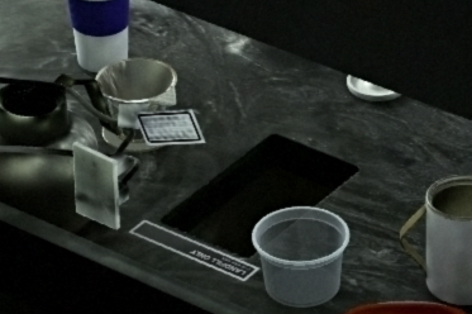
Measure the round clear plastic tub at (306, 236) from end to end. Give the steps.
Physical span ≈ 12.9 cm
Edges: (300, 206), (300, 307)
Span in the image = 307 - 206 = 101 px
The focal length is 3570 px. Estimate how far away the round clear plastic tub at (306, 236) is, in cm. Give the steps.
Distance = focal length × physical span / span in the image = 3570 × 12.9 / 101 = 456.0 cm
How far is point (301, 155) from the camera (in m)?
4.636
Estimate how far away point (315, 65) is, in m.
4.781
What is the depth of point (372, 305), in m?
4.228
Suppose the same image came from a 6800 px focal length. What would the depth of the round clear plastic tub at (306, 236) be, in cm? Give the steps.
Distance = focal length × physical span / span in the image = 6800 × 12.9 / 101 = 868.5 cm
